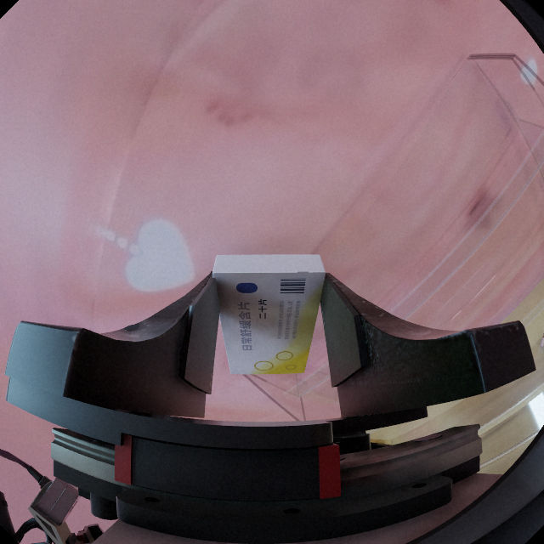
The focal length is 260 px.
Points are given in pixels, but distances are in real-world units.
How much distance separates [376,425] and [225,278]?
0.098 m

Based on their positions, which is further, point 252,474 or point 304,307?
point 304,307

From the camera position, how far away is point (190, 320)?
0.298ft

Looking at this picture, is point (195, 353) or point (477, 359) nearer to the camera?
point (477, 359)

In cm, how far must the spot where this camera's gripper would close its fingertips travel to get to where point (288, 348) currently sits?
6.3

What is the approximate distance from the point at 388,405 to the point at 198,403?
8.0 centimetres

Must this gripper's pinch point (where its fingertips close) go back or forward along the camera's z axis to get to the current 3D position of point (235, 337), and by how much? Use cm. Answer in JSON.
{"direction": "forward", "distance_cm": 2.0}

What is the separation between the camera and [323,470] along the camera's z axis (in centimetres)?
2.6

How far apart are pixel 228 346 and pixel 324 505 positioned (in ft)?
0.488

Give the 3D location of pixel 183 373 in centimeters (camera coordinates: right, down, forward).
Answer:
(-3.1, 3.5, 8.0)

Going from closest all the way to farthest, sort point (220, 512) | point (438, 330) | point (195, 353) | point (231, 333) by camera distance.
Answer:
1. point (220, 512)
2. point (438, 330)
3. point (195, 353)
4. point (231, 333)

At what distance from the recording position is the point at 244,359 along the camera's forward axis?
0.179 m

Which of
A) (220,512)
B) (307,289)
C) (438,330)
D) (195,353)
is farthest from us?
(307,289)

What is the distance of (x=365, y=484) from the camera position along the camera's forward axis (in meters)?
0.028

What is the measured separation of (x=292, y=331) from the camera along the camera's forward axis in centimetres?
16.0

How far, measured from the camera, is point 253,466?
2.6 cm

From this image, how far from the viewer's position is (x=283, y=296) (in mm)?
141

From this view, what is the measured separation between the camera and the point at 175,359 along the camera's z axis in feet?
0.256

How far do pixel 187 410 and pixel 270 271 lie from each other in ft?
0.256

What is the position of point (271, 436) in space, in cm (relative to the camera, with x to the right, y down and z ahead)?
(0.0, 2.1, 2.7)

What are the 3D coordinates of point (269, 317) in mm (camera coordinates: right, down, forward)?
(-1, 27, 152)

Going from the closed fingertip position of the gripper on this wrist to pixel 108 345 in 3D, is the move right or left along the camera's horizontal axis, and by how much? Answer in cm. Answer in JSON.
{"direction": "left", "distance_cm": 3.0}

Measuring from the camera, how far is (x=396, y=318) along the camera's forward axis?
84 mm

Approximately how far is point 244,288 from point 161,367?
0.246 ft

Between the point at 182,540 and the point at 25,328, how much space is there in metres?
0.044

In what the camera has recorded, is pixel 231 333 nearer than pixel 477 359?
No

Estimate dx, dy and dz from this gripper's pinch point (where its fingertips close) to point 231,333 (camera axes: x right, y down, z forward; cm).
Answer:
(-2.5, 4.0, 1.7)
